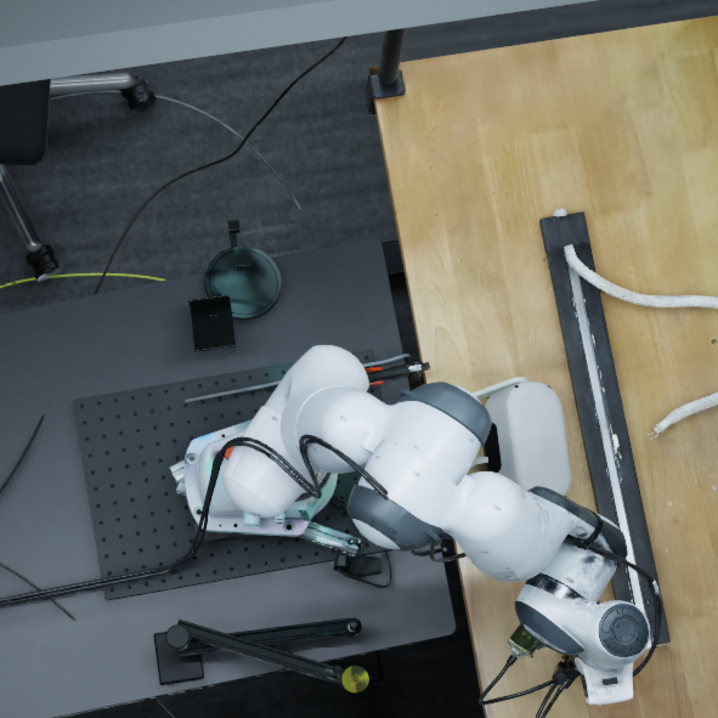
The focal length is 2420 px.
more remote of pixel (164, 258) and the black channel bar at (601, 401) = Pixel (164, 258).
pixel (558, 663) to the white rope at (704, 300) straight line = 0.6 m.
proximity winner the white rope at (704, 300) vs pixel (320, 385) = Pixel (320, 385).
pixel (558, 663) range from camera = 3.5 m.
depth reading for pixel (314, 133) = 4.5 m.
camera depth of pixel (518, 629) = 3.3 m.
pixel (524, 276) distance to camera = 3.7 m.
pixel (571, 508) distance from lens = 3.1 m.
